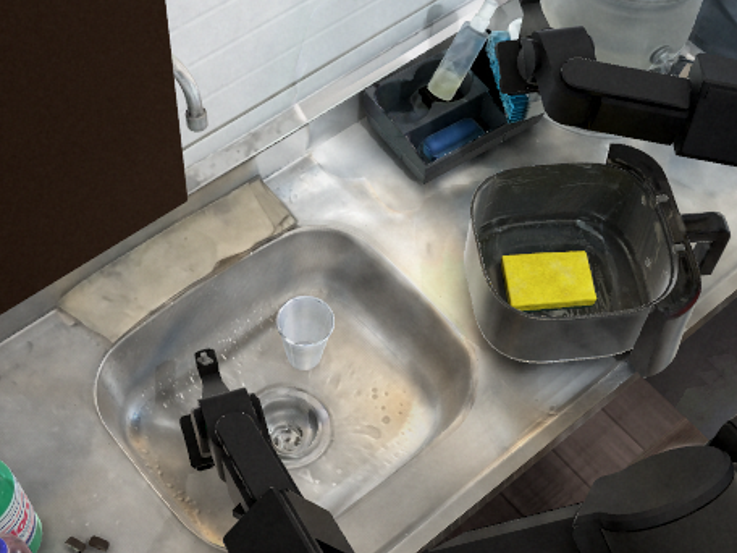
Q1. Say the depth of the clear spray bottle @ column 448, row 83.
Options: 9.1 feet | 5.6 feet
A1. 5.6 feet

Q2. How much extra distance from the camera does the beige folded cloth @ column 139, row 272 have compared with the spot at pixel column 581, row 511?
Options: 3.4 feet | 1.8 feet | 6.5 feet
A2. 1.8 feet

Q3. The black air fryer basket @ column 632, row 299 is how far from the camera?
Options: 8.1 feet | 5.2 feet | 12.5 feet
A3. 5.2 feet

Q4. The spot at pixel column 256, row 380 vs the spot at pixel column 503, row 497: is the first one farther from the camera?
Options: Yes | No
A4. No

Q5. Please tell me the depth of the spot at pixel column 711, row 172 as seen from the camera.
Options: 5.6 feet | 9.2 feet | 3.4 feet
A5. 5.6 feet

Q6. Say the depth of the spot at pixel column 155, row 131.
Options: 2.9 feet | 1.4 feet
A6. 2.9 feet

Q7. How far is the spot at pixel column 96, row 5 from where the picture was taken?
Options: 1.2 feet | 0.6 feet | 2.4 feet | 4.9 feet
A7. 2.4 feet

